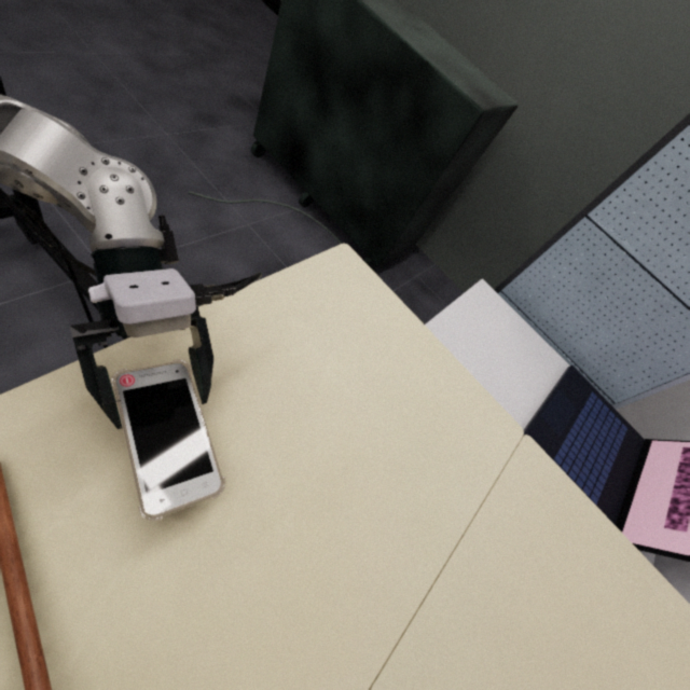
**Please determine how far apart the white smartphone at 164,485 and pixel 183,152 are.**
Just about 72.2 in.

**distance camera pixel 322,375**
Close to 18.7 in.

**Is it pixel 239,262 or the white smartphone at 164,485 that's closer to the camera?**
The white smartphone at 164,485 is closer.

